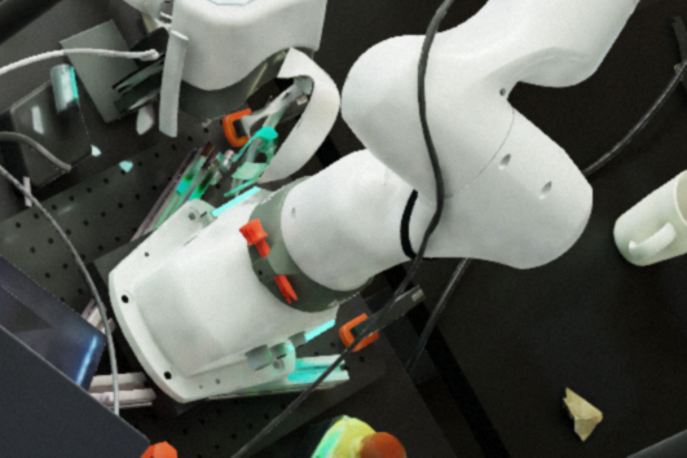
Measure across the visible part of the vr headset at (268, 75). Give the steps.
True span ≈ 15.4 cm
Edges: (163, 75), (328, 75)
Span in pixels = 328 - 163 = 165 px
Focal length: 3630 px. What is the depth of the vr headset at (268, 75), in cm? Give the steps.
Distance from the camera = focal length × true span / span in pixels = 3630 × 15.4 / 165 = 338.8 cm
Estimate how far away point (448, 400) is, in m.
4.691
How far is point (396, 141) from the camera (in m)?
3.104
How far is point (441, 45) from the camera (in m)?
3.123
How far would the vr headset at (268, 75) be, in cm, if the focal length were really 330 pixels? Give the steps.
Distance from the camera = focal length × true span / span in pixels = 330 × 15.4 / 165 = 30.8 cm
